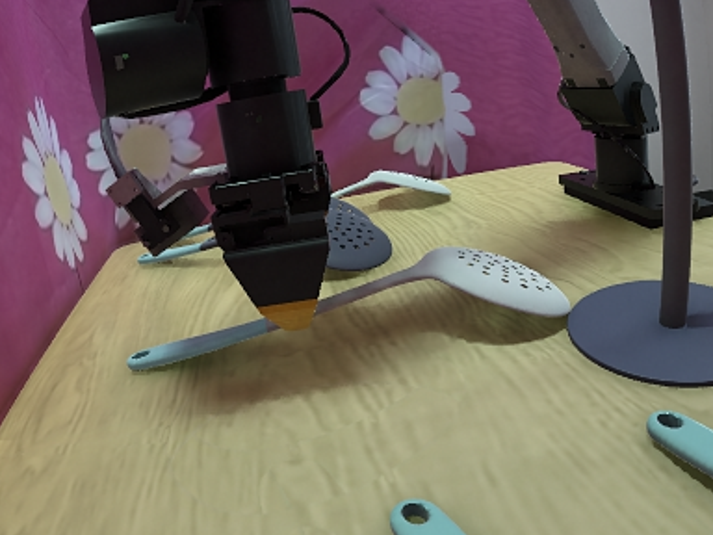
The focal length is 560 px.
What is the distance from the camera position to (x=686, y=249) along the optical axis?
0.300 m

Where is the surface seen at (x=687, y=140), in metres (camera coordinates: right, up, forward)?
(0.191, 0.075, 0.279)

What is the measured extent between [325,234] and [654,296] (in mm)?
241

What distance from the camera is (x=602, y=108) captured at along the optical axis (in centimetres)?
52.5

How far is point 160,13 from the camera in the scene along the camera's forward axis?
0.892 feet

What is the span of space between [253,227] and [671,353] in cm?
25.6

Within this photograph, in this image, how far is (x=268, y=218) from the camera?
304 mm

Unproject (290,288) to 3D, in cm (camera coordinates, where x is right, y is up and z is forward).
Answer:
(-3.7, -1.2, 31.3)

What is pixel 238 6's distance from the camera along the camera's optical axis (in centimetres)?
28.9

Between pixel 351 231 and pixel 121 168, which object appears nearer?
pixel 121 168

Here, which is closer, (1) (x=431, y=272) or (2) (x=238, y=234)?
(2) (x=238, y=234)

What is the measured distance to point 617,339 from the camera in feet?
1.051

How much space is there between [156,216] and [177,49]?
0.346 ft

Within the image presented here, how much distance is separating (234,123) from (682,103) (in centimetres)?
25.9

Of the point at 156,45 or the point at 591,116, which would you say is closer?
the point at 156,45

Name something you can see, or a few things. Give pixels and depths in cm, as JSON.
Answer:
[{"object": "dark grey utensil rack", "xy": [628, 339], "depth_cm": 31.8}]

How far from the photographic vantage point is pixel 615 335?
32.5 cm

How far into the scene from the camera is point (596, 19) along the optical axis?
0.473 m
